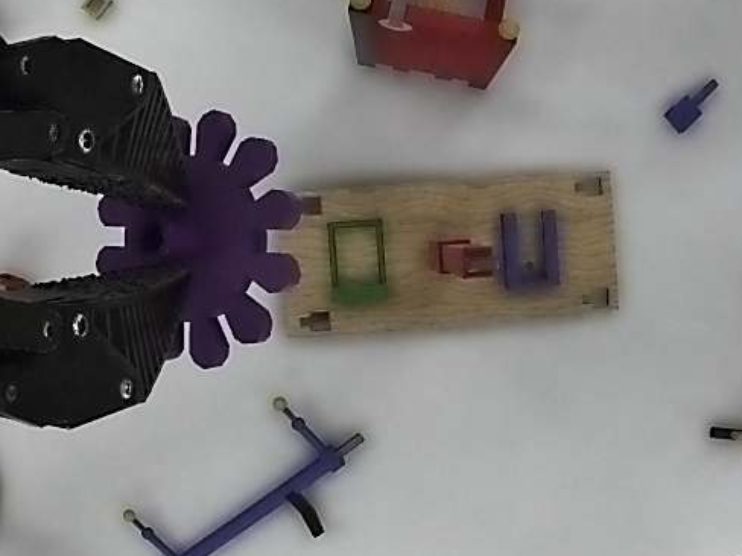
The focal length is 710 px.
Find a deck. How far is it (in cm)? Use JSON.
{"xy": [493, 262], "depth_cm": 25.7}
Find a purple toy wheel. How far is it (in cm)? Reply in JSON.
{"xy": [228, 202], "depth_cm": 20.0}
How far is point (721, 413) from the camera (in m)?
0.397
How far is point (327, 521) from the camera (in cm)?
39.8
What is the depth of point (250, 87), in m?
0.398
